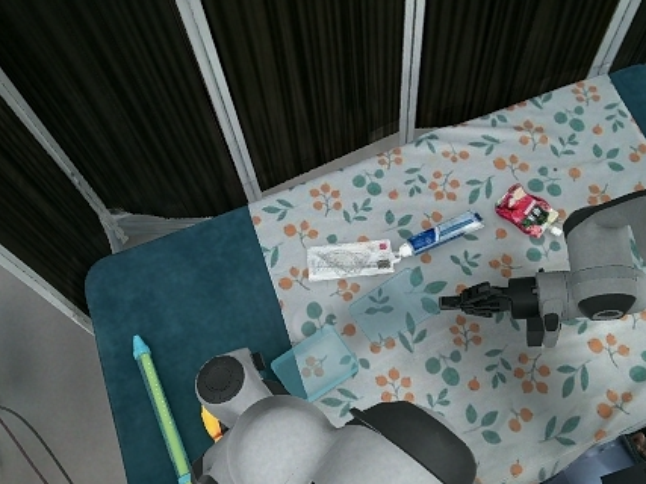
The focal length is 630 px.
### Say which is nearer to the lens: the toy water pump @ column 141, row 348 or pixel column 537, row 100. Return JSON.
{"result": "toy water pump @ column 141, row 348"}

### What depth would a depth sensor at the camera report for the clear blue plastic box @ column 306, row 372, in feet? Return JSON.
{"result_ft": 4.1}

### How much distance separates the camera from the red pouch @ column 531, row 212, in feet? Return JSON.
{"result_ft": 4.4}

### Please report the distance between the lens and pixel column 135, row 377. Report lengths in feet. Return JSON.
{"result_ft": 4.1}

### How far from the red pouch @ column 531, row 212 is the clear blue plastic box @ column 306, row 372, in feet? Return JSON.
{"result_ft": 1.9}

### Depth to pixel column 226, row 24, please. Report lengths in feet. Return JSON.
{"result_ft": 4.5}

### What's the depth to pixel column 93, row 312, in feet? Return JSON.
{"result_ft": 4.4}

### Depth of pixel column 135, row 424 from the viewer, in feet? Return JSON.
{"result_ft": 4.0}

